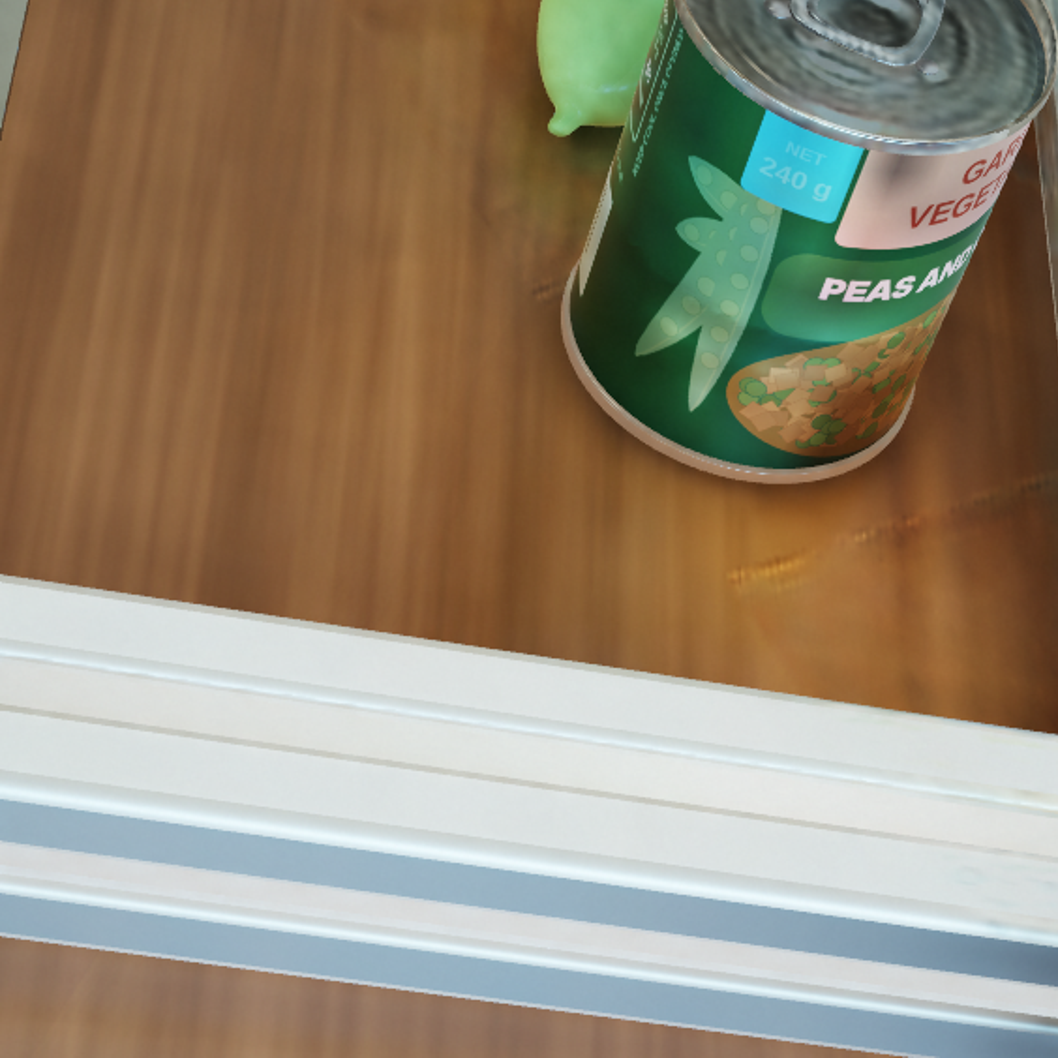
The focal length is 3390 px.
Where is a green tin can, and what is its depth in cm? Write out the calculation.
Pixel: (846, 272)
Opposite edges: (624, 122), (976, 240)
Size in pixels = √((976 - 624)² + (240 - 122)²) = 371 px
Physical size ≈ 6.3 cm
Depth = focal length × physical size / size in pixels = 3390 × 6.3 / 371 = 57.6 cm
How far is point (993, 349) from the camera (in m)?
0.64
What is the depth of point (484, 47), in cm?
66.5
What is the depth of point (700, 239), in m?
0.57
